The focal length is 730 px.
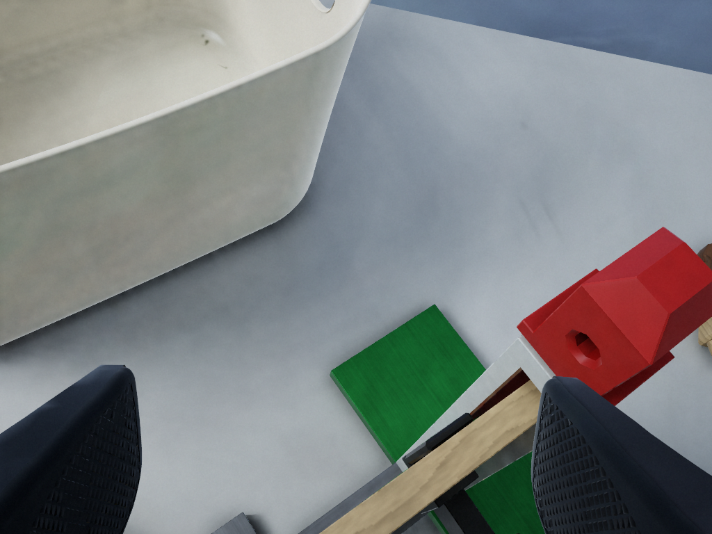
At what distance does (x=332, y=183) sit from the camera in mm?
403

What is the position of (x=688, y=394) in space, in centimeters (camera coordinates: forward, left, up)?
(37.9, -17.3, -6.6)

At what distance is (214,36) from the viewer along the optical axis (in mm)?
429

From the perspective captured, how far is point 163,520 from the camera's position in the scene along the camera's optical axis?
0.315 meters

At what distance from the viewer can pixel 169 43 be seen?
0.425 m

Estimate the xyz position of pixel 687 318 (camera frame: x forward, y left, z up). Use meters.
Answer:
(0.154, -0.070, -0.011)

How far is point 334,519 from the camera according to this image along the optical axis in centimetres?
31.7

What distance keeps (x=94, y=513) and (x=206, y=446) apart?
234 mm

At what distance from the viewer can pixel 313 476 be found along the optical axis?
0.333 meters

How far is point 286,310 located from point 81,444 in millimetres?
268

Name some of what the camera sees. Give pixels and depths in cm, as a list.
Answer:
- post cap (627, 306): 15.4 cm

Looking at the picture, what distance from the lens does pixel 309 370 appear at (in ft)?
1.163

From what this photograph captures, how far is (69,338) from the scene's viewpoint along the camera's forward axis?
1.128 ft

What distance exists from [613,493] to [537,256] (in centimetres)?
31.7

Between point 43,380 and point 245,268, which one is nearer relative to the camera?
point 43,380

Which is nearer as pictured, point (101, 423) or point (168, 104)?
point (101, 423)

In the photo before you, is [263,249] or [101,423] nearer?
[101,423]
